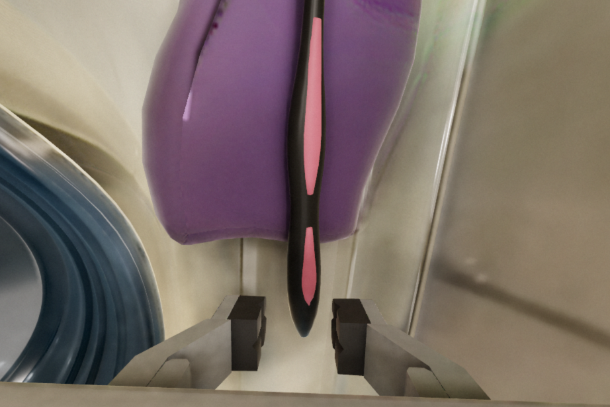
My hand camera: how far up or down to the point at (115, 327) from my aim?
a. 5.0cm down
b. 5.0cm up
Answer: a
Need the vertical delta between the gripper's pointing axis and the point at (120, 254) in tool coordinates. Give it in centimetres.
Answer: 1.2cm up.
Give me the fingertip distance to the point at (51, 296).
a. 6.2cm
b. 52.7cm
c. 25.8cm
d. 12.6cm
Answer: c
